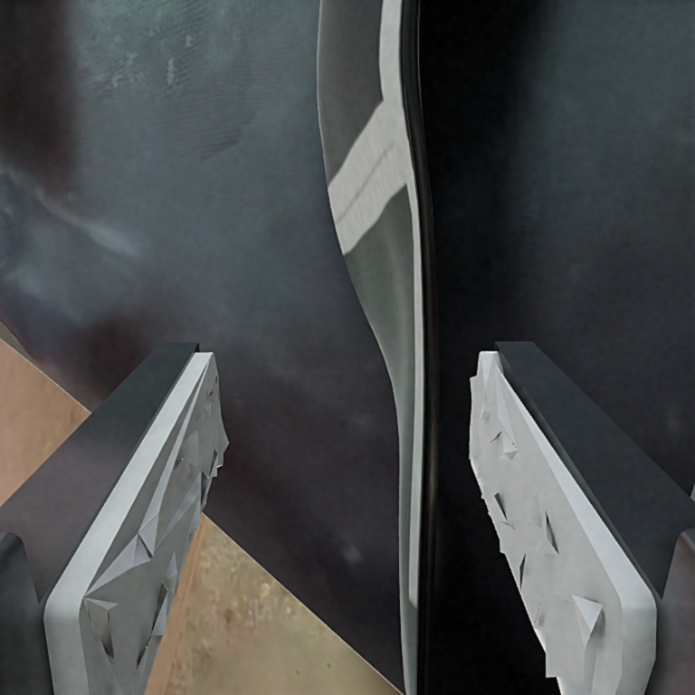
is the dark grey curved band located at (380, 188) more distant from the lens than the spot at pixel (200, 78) No.
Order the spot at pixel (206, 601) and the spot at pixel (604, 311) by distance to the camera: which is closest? spot at pixel (604, 311)
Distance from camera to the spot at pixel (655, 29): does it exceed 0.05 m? Yes.
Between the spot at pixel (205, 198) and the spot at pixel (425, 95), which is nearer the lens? spot at pixel (425, 95)
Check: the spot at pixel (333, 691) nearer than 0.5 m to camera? No.
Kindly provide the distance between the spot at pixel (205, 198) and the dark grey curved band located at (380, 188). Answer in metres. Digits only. 0.085
